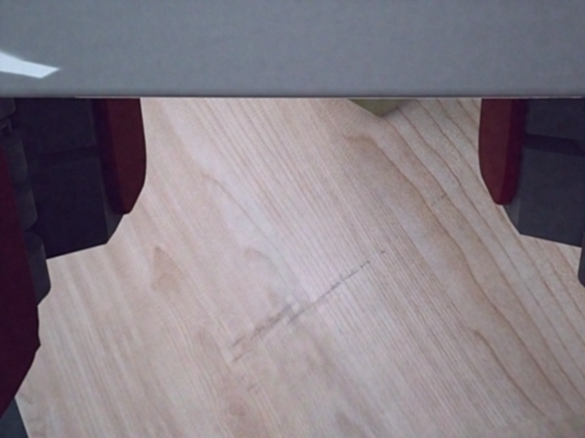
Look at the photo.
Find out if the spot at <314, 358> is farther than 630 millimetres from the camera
nope
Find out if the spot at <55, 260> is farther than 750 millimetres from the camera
nope
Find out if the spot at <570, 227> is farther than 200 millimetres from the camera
nope
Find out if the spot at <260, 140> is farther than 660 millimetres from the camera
nope
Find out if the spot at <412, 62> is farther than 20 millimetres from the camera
yep
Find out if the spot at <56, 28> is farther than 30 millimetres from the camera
yep
